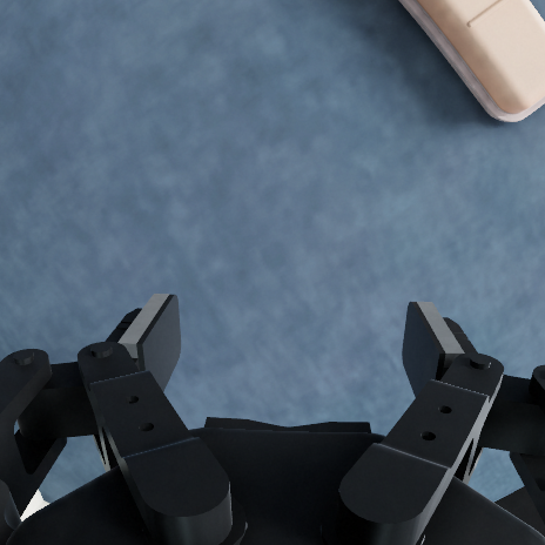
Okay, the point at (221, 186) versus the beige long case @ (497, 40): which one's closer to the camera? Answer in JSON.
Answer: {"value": "beige long case @ (497, 40)"}
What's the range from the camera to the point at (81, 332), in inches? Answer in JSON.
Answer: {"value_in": 10.2}
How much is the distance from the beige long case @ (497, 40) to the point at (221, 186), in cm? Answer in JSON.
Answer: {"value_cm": 14.3}
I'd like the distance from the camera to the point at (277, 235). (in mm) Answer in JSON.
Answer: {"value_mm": 239}
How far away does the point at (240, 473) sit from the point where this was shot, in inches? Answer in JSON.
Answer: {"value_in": 3.0}
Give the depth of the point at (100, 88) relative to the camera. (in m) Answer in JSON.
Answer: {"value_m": 0.221}
